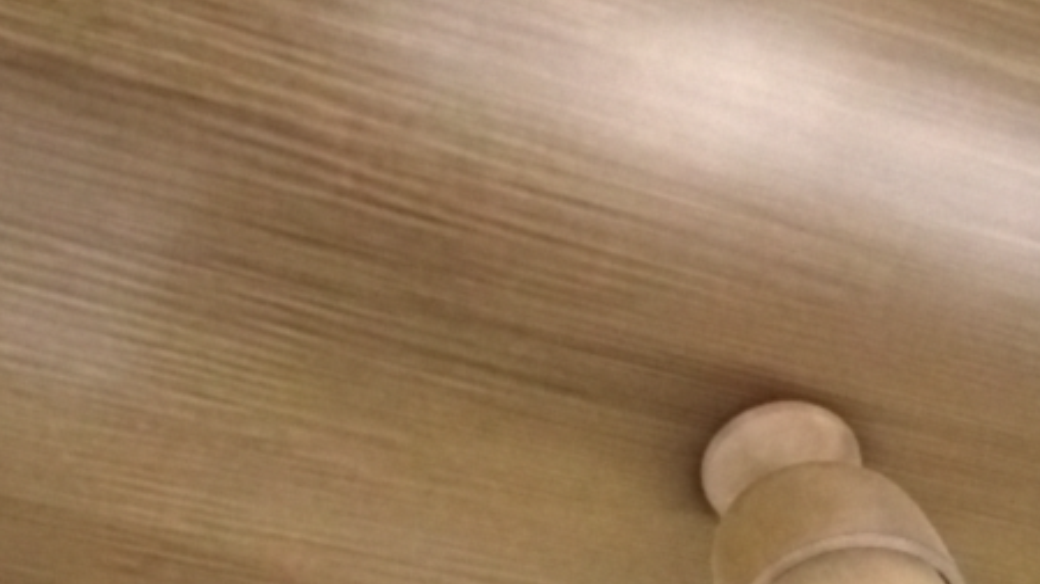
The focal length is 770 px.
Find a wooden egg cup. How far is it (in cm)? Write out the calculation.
Position in the image: (795, 506)
Edge pixels: (711, 560), (914, 503)
Size in pixels = √((914 - 711)² + (560 - 503)²) = 211 px
Actual size ≈ 4.4 cm
Distance from the camera = focal length × actual size / size in pixels = 770 × 4.4 / 211 = 16.1 cm
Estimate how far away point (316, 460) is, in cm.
21.0
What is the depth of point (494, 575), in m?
0.225
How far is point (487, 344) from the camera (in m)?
0.194
